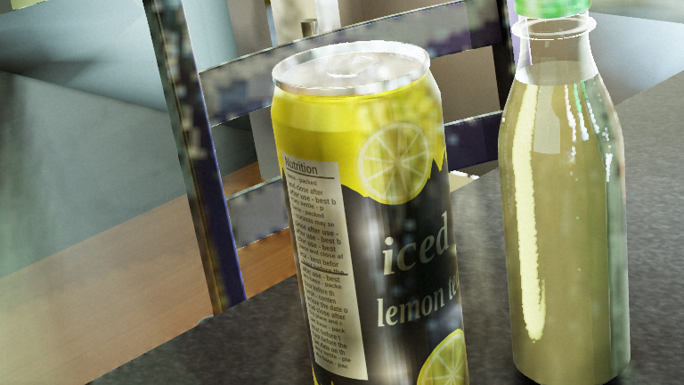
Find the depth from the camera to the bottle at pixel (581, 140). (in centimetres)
41.8
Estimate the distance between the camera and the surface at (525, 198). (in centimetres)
43.2
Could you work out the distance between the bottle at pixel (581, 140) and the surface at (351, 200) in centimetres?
9.2
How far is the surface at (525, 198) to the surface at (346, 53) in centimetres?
8.7
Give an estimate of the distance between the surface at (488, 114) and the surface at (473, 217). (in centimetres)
62.5
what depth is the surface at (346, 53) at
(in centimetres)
41.9
